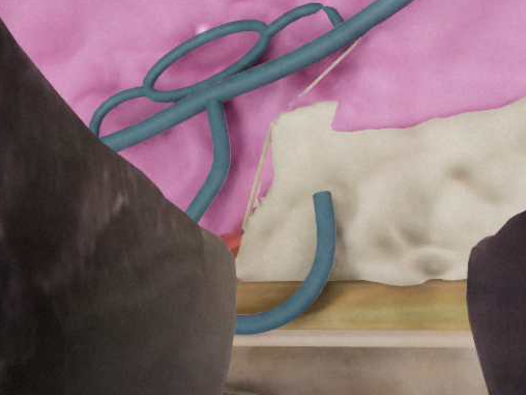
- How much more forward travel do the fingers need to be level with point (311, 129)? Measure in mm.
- 125 mm or so.
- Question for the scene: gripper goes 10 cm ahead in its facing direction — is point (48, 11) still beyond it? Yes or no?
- Yes
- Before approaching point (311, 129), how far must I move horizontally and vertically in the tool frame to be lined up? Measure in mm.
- The gripper should go 7 mm left and 47 mm down.
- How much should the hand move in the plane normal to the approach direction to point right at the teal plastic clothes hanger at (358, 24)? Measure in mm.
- Go 9 mm right and 18 mm down.
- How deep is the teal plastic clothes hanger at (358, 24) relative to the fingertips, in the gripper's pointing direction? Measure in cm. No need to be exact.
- Looks like 14 cm.
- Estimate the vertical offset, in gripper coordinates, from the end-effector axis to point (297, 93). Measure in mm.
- In the gripper's frame, the vertical correction needed to align with point (297, 93) is 40 mm down.
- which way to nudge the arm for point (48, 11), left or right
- For point (48, 11), it's left.
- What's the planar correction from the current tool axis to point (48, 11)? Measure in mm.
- To center point (48, 11) on the tool axis, the gripper moves 112 mm left and 29 mm down.
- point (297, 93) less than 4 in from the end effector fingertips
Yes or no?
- No
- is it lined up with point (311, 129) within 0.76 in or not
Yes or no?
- No
